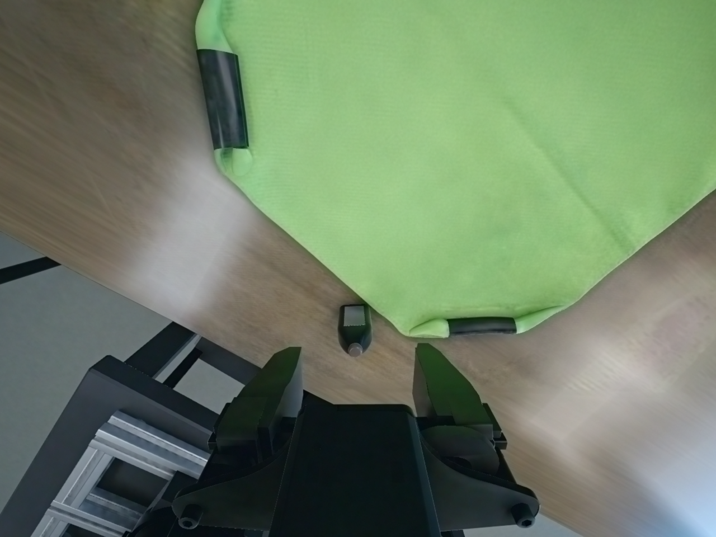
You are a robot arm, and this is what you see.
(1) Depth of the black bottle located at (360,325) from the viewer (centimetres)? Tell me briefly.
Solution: It's 17.9 centimetres away.
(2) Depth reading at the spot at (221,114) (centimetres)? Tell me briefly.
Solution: Estimated at 15.9 centimetres.
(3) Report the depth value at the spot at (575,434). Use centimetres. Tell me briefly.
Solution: About 25.2 centimetres.
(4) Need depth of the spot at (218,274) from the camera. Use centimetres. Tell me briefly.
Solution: Looks like 20.1 centimetres.
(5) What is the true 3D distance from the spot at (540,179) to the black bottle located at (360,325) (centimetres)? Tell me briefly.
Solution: That's roughly 14.5 centimetres.
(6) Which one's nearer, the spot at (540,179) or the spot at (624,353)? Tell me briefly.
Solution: Looks like the spot at (540,179).
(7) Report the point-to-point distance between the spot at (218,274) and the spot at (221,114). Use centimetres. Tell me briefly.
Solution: Somewhere around 10.0 centimetres.
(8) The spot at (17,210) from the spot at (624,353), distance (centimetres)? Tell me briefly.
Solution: Just about 43.5 centimetres.
